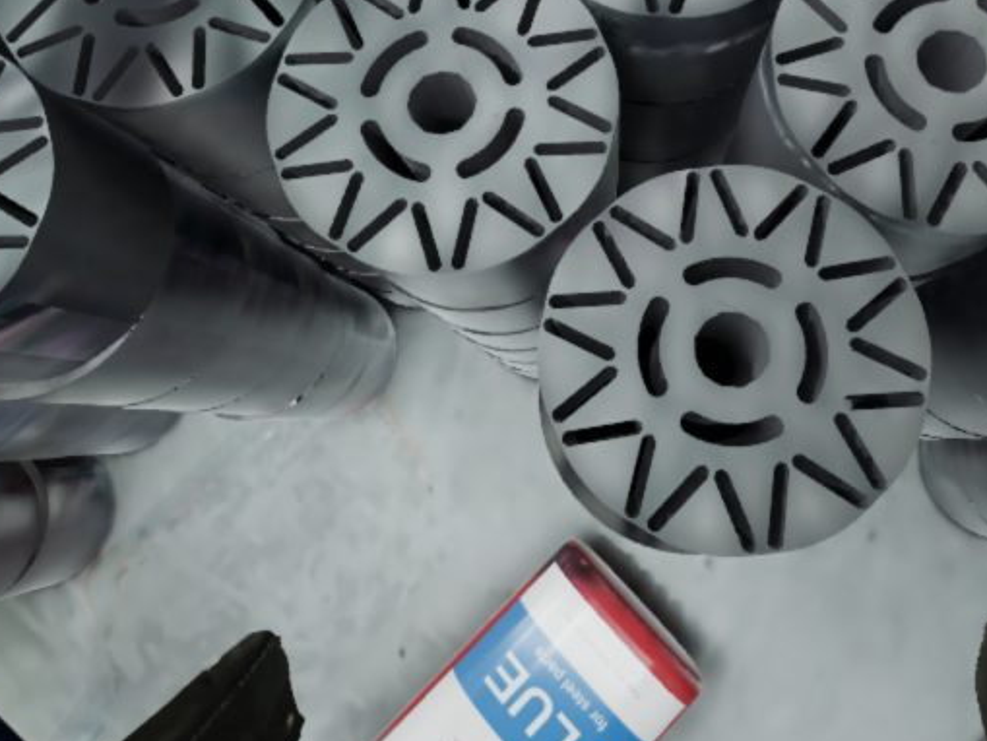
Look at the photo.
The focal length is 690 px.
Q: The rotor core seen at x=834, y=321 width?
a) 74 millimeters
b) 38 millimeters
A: a) 74 millimeters
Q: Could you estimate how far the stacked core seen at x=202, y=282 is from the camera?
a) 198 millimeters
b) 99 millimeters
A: a) 198 millimeters
